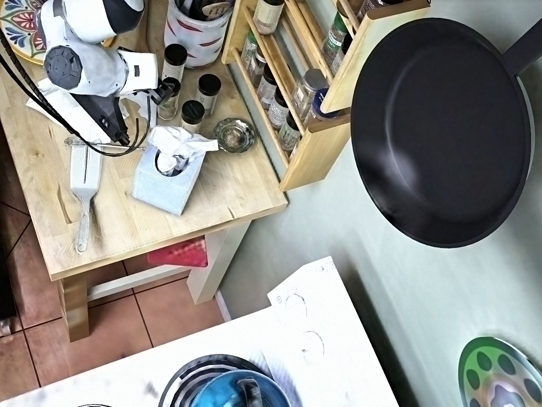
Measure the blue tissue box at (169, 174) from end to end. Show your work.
Real span ≈ 18.3 cm
Opposite edges: (157, 207), (187, 129)
Apparent span = √((187 − 157)² + (207 − 129)²) = 84 px
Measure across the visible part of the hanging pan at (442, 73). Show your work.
Real span ≈ 26.6 cm
Opposite edges: (445, 248), (446, 18)
Apparent span = √((446 − 445)² + (248 − 18)²) = 230 px
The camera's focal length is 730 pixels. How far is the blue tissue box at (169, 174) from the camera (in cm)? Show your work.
Distance from the camera = focal length × real span / apparent span = 730 × 18.3 / 84 = 159.0 cm
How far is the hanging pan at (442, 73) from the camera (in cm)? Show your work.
Distance from the camera = focal length × real span / apparent span = 730 × 26.6 / 230 = 84.4 cm
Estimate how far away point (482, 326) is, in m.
1.09
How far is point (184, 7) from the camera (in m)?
1.64
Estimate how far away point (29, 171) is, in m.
1.54
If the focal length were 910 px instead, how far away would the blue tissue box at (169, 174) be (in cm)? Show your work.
Distance from the camera = focal length × real span / apparent span = 910 × 18.3 / 84 = 198.2 cm
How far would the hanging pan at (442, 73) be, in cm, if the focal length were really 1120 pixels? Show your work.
Distance from the camera = focal length × real span / apparent span = 1120 × 26.6 / 230 = 129.5 cm
